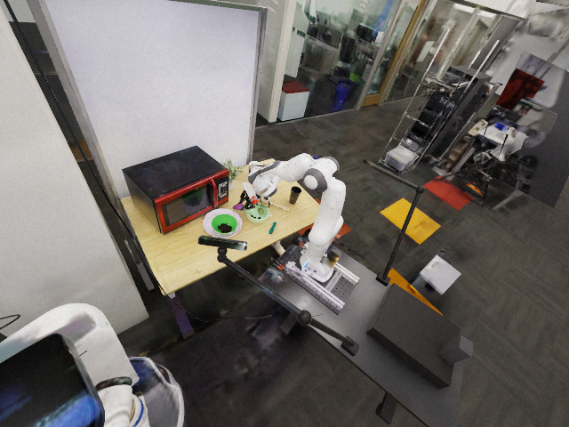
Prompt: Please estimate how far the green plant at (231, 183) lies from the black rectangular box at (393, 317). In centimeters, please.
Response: Approx. 131 cm.

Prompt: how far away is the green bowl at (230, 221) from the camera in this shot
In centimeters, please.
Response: Approx. 161 cm.

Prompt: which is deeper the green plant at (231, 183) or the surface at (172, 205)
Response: The green plant at (231, 183).

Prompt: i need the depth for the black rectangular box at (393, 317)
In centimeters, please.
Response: Approx. 140 cm.

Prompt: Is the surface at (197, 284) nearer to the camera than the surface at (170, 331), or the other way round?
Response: The surface at (170, 331).

